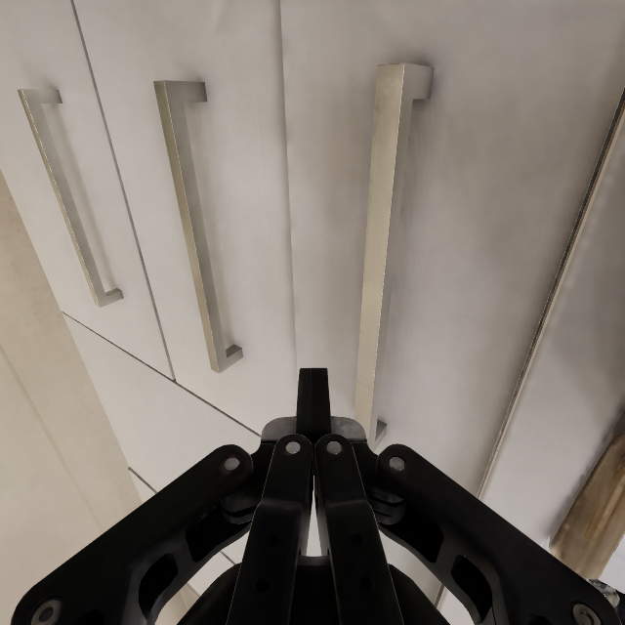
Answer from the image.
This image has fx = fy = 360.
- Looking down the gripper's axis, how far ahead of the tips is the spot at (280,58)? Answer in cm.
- 12.8 cm or so.
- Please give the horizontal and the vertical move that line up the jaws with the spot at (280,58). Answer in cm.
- That's 1.9 cm to the left and 13.1 cm up.
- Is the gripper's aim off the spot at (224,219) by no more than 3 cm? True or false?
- False.
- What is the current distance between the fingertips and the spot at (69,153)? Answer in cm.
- Close to 41.6 cm.
